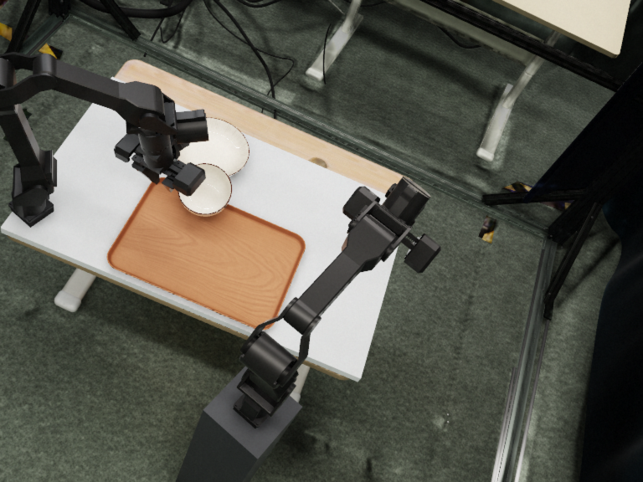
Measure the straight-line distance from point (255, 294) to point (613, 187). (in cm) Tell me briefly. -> Looks like 144 cm.
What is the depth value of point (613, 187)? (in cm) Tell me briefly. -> Roughly 241 cm.
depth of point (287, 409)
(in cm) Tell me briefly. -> It's 143 cm away.
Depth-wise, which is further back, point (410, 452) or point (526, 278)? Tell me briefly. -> Point (526, 278) is the more distant one.
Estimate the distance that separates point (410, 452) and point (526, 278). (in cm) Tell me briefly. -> 84 cm or so.
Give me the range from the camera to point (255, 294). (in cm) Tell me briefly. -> 154 cm from the camera.
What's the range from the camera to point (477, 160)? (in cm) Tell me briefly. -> About 288 cm from the camera.
